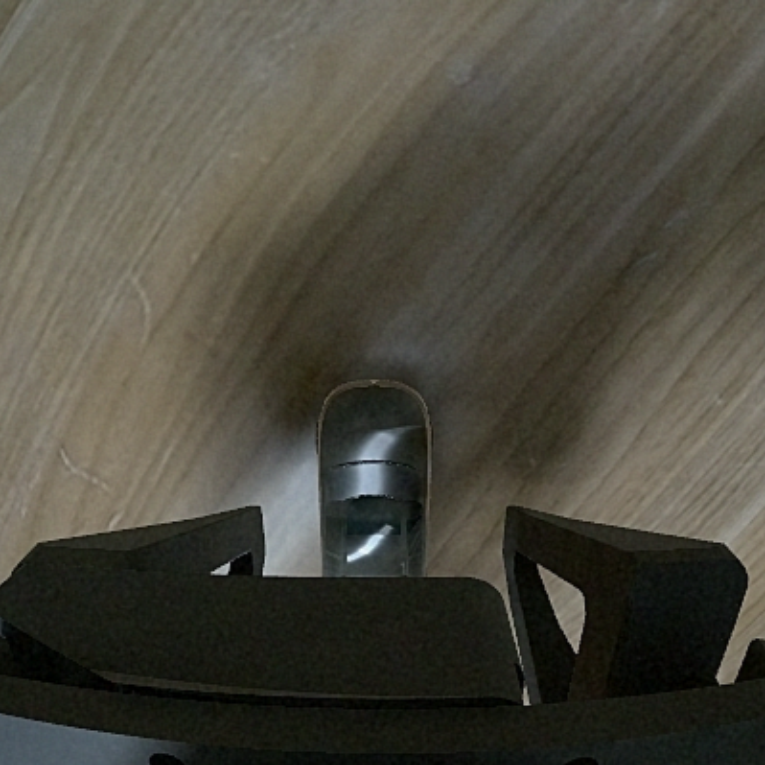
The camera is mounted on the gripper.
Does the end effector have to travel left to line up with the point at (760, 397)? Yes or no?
No.
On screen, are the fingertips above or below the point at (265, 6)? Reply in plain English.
The fingertips appear below the point at (265, 6) in the picture.
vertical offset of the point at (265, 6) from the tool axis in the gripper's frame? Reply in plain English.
The up/down offset of the point at (265, 6) from the tool axis, in the gripper frame, is 138 millimeters up.
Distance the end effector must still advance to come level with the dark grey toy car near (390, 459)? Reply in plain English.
The approach-axis offset between the TCP and the dark grey toy car near (390, 459) is 8 millimeters.
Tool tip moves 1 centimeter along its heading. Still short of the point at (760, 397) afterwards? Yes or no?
Yes.
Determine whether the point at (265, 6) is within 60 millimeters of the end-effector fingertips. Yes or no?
No.
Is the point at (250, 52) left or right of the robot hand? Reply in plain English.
Measured against the claw, the point at (250, 52) lies left.
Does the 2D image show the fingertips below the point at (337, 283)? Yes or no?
Yes.
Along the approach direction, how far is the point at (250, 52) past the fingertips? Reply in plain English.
Along the tool axis, the point at (250, 52) sits beyond the tool tip by 24 millimeters.
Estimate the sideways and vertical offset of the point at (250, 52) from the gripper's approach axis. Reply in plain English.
The in-plane displacement from the gripper axis to the point at (250, 52) amounts to 35 millimeters left and 125 millimeters up.
